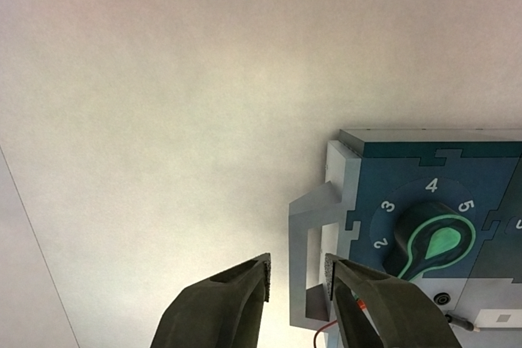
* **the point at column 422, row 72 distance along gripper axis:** 8.5 cm
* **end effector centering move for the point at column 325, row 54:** Right 2.4 cm; up 14.4 cm
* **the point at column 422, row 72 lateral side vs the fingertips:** Right
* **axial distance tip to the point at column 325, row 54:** 8.4 cm
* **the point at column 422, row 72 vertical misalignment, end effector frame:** Up 13.1 cm
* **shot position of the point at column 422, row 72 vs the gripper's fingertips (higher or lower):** Higher
